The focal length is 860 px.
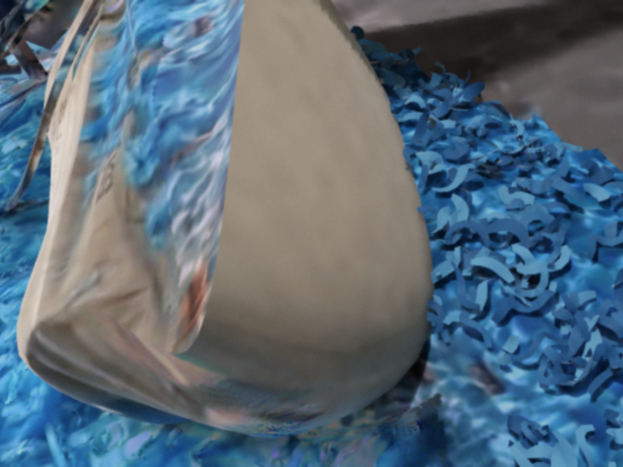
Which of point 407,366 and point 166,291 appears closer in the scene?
point 166,291

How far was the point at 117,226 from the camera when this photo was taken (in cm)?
50.7

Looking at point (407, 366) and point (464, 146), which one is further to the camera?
point (464, 146)

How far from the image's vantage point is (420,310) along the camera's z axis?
58.6 cm

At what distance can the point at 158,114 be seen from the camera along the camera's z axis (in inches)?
20.67

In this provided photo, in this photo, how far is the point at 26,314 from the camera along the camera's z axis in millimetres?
507

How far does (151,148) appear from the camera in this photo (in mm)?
518

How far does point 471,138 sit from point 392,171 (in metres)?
0.108

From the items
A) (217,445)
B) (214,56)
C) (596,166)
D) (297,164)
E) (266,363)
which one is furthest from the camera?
(596,166)

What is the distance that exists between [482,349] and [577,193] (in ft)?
0.475

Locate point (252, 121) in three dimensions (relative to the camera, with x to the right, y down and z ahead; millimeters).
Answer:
(-33, -62, 478)

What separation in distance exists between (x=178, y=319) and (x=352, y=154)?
197mm

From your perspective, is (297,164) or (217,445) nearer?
(297,164)

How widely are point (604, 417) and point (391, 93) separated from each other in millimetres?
368

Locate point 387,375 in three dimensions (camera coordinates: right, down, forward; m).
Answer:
(0.048, 0.089, 0.546)

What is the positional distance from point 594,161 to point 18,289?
0.482 meters

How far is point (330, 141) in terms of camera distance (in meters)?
0.555

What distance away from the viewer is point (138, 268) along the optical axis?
1.581ft

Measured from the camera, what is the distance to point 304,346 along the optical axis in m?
0.458

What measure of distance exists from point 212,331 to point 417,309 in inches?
8.24

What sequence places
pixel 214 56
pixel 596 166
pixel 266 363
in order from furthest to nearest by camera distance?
1. pixel 596 166
2. pixel 214 56
3. pixel 266 363

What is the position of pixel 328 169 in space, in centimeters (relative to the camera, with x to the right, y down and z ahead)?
(1.0, -3.9, 53.2)

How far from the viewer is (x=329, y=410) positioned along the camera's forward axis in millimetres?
507
